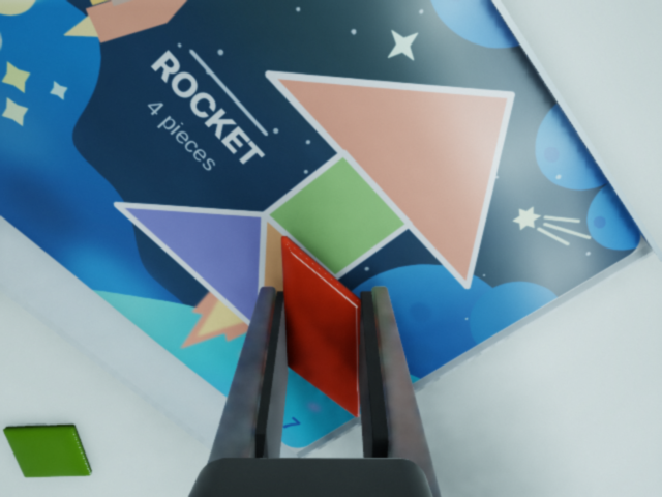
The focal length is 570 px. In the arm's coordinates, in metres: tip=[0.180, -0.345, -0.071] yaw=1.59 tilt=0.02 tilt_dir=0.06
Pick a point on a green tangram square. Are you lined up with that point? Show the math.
Green tangram square: pixel (64, 442)
Where the gripper would land: (324, 290)
Offset right in the picture ~ -0.110 m
Offset up in the picture ~ -0.089 m
Picture right, in the arm's axes = (cos(yaw), sin(yaw)) = (cos(1.59), sin(1.59)) = (-0.019, 1.000)
Picture up, in the arm's axes = (-sin(yaw), cos(yaw)) = (-1.000, -0.019)
Move = offset right * picture right + offset up * picture up = -0.110 * (-0.019, 1.000) + (-0.089) * (-1.000, -0.019) = (0.091, -0.108) m
New position = tip + move = (0.180, -0.345) + (0.091, -0.108) = (0.271, -0.453) m
Length of the move = sqrt(0.091**2 + (-0.108)**2) = 0.141 m
Lined up (within 0.02 m)? 0.141 >= 0.02, so no
